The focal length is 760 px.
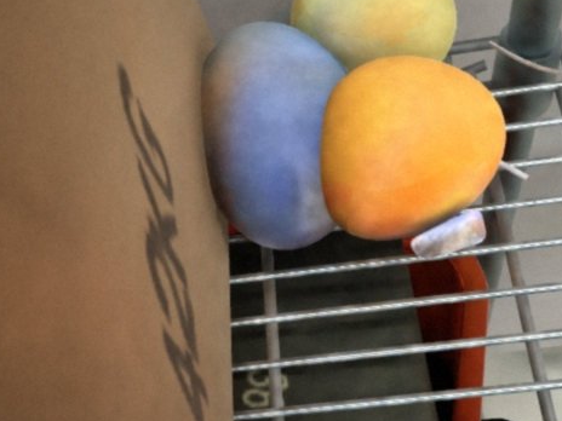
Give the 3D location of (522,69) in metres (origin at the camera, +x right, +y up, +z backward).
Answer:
(0.113, 0.066, -0.357)

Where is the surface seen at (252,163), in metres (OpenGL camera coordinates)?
(-0.011, 0.018, -0.299)

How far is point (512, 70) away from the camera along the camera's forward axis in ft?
1.183

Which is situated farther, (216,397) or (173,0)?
(173,0)

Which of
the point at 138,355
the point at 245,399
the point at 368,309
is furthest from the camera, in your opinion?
the point at 245,399

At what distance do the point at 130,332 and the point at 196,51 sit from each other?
6.76 inches

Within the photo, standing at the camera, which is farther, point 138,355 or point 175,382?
point 175,382

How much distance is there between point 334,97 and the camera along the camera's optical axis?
300mm

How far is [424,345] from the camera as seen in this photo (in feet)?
0.990

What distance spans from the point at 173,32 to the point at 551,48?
6.94 inches

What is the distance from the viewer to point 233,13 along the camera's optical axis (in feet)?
1.465

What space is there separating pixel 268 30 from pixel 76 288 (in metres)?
0.198

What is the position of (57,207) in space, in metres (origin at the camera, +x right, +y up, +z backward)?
(-0.046, 0.001, -0.156)

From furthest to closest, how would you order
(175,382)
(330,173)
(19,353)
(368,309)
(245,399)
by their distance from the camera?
1. (245,399)
2. (368,309)
3. (330,173)
4. (175,382)
5. (19,353)

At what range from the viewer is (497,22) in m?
0.468

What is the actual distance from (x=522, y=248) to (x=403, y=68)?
0.093 m

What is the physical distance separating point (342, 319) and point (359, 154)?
137 millimetres

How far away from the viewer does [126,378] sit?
7.12 inches

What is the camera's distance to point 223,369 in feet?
0.948

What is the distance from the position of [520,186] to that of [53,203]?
35.9 centimetres

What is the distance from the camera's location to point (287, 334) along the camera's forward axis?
0.383 m

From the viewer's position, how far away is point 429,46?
32.7cm
